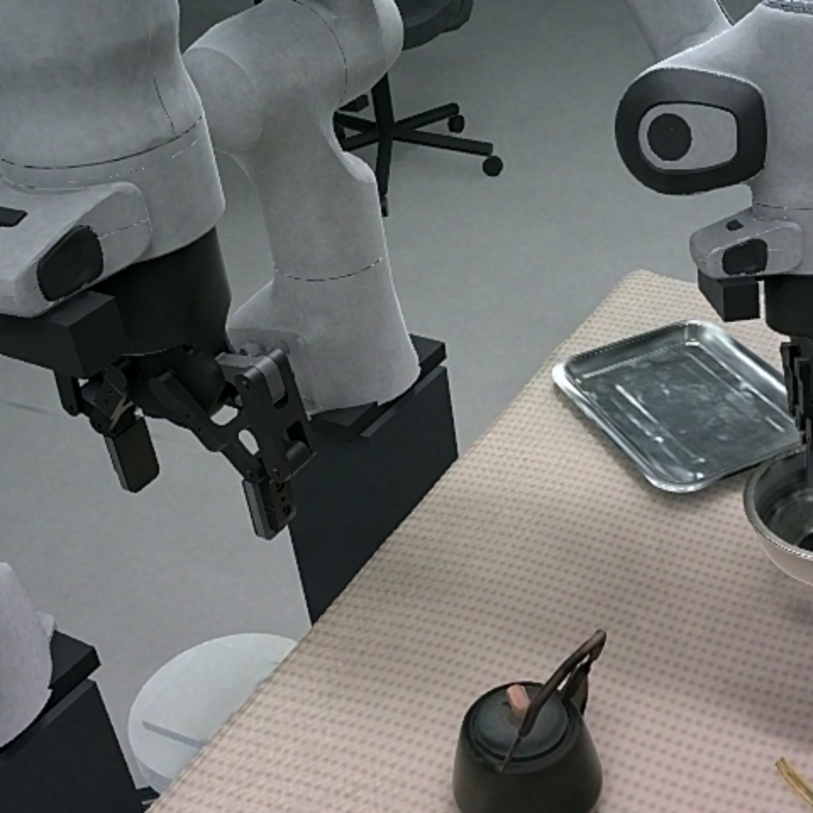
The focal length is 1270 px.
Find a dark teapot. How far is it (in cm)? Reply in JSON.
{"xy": [537, 788], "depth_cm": 81.0}
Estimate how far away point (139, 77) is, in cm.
50.3
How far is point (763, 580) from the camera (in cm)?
102.8
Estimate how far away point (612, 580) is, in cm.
104.1
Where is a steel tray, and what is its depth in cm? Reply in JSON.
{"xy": [693, 393], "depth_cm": 125.7}
